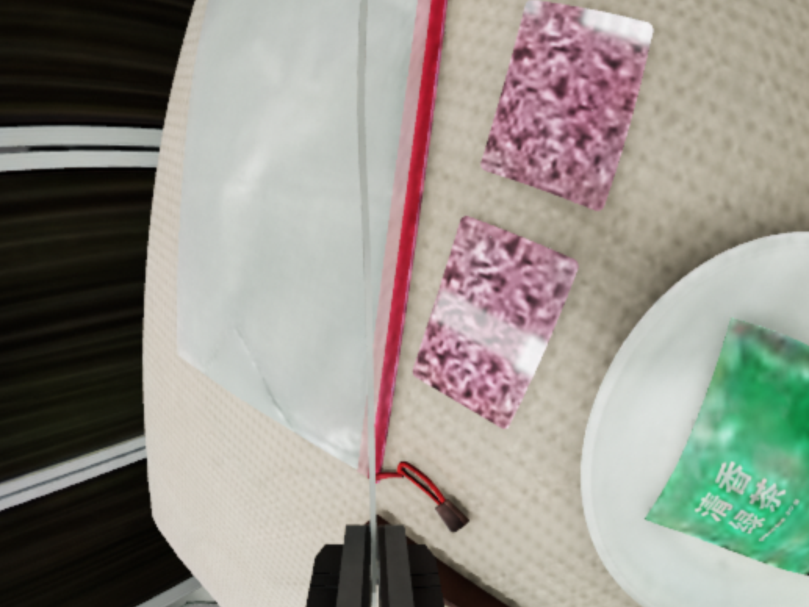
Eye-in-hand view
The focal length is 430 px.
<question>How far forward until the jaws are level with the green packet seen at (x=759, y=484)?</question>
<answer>0.010 m</answer>
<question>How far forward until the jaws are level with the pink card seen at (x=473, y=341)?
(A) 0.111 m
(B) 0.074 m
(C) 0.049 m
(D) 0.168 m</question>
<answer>(A) 0.111 m</answer>
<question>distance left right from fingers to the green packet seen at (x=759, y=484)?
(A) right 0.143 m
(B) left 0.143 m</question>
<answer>(A) right 0.143 m</answer>
